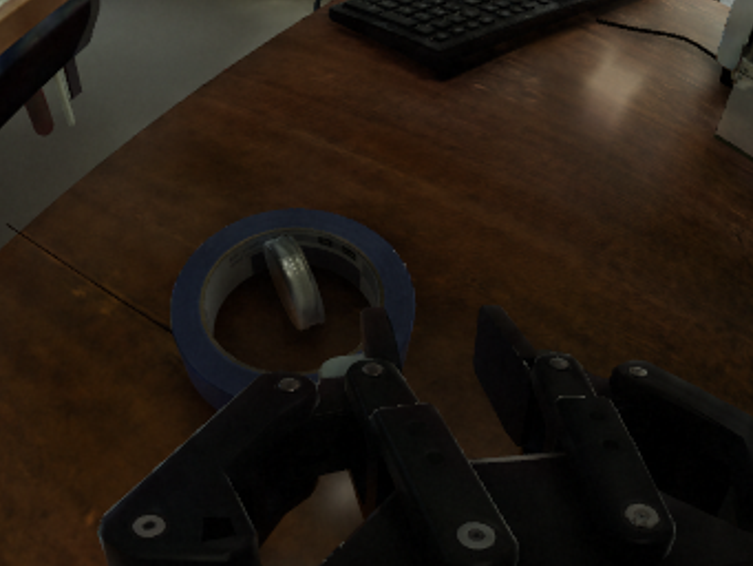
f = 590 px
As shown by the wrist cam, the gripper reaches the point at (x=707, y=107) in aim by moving up.
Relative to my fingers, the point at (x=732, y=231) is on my right.
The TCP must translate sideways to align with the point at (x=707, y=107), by 31 cm to the right.
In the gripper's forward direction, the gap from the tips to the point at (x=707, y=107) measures 29 cm.
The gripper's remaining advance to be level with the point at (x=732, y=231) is 16 cm.
